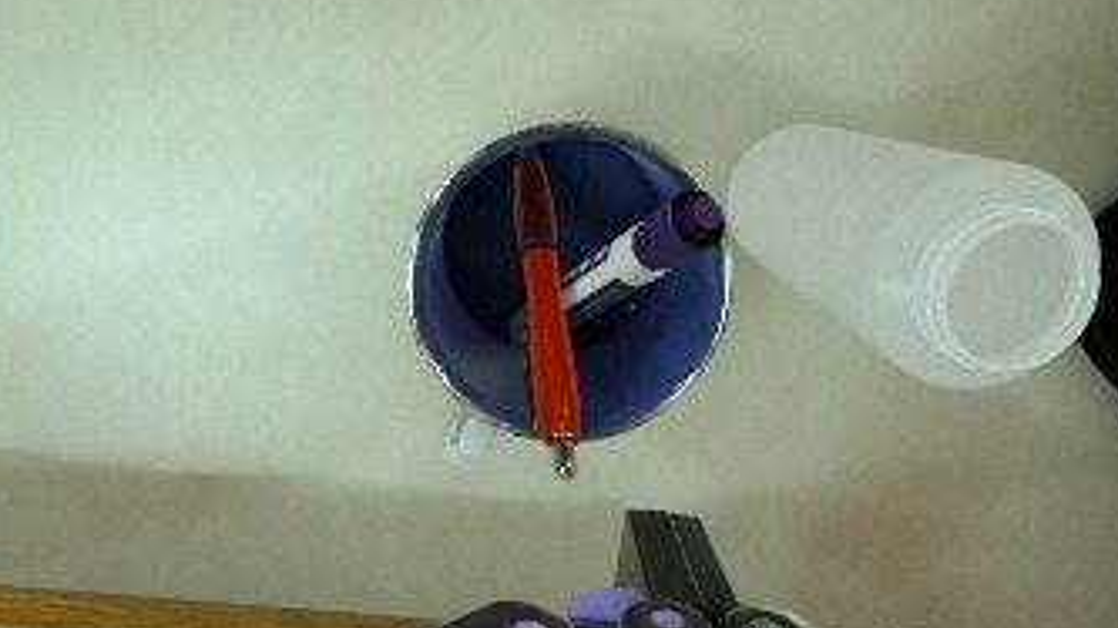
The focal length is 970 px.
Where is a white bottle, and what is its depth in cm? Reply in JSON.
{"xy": [928, 226], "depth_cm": 21.7}
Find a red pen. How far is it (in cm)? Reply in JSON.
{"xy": [538, 256], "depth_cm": 32.3}
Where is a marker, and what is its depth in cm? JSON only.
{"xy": [606, 273], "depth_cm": 30.2}
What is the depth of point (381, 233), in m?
0.372
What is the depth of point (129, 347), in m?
0.387
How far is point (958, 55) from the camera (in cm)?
35.1
